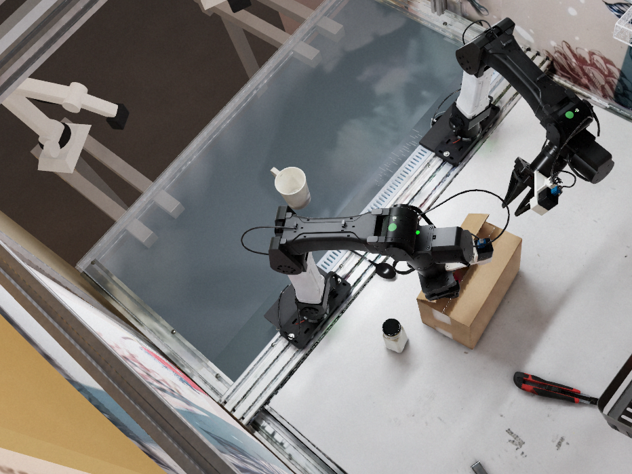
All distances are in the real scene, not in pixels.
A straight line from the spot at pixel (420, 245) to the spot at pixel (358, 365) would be 0.52 metres long.
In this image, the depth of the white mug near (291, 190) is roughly 1.90 metres.
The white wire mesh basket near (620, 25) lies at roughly 1.49 metres from the camera.
